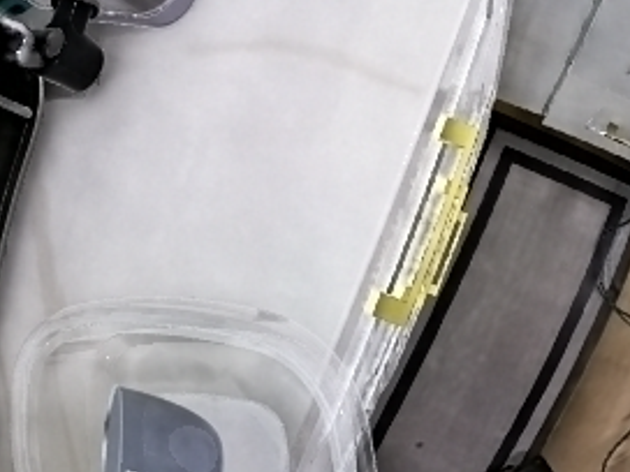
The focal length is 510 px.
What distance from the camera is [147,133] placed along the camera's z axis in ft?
0.798

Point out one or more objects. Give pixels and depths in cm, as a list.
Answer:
- blue cup (179, 445): 17.9 cm

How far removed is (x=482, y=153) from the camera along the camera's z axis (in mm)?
1076

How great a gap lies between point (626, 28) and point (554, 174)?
1.888 ft

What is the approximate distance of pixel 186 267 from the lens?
0.231m

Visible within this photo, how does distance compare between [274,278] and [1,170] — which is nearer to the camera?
[274,278]

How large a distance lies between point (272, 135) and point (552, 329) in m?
0.974

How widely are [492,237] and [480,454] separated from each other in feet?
1.598

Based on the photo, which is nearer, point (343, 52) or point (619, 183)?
point (343, 52)

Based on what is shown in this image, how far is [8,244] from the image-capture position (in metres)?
0.266

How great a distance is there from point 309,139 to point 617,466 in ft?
3.762

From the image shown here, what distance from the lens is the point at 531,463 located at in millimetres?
892

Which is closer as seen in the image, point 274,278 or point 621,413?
point 274,278

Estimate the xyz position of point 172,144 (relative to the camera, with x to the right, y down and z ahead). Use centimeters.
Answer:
(-6.9, -4.5, 23.8)

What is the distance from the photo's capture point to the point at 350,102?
216 millimetres

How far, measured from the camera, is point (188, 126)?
0.776ft

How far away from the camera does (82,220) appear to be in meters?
0.250

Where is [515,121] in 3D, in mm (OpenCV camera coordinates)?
(446, -261, 1062)
